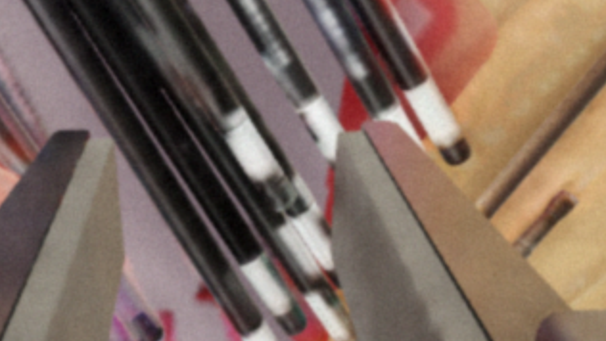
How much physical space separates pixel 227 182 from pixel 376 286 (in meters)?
0.10

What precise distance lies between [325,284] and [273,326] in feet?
0.06

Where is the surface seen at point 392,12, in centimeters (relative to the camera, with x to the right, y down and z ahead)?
(1.9, -3.5, 16.6)

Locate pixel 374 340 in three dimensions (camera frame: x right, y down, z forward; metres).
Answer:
(0.007, 0.016, 0.068)

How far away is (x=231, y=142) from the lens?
15.1 centimetres

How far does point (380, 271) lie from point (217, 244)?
0.332 ft

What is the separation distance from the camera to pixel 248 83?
0.542 ft

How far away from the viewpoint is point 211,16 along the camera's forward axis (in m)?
0.16

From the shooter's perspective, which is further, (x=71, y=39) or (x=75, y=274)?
(x=71, y=39)

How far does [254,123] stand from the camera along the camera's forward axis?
15.7 centimetres

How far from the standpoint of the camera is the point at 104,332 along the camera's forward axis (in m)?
0.07

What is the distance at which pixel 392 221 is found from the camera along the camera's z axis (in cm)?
6.5

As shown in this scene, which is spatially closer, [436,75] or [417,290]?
[417,290]

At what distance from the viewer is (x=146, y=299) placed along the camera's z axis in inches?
6.53

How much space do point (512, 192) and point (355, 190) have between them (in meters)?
0.13

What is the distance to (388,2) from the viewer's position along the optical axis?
16.5 cm
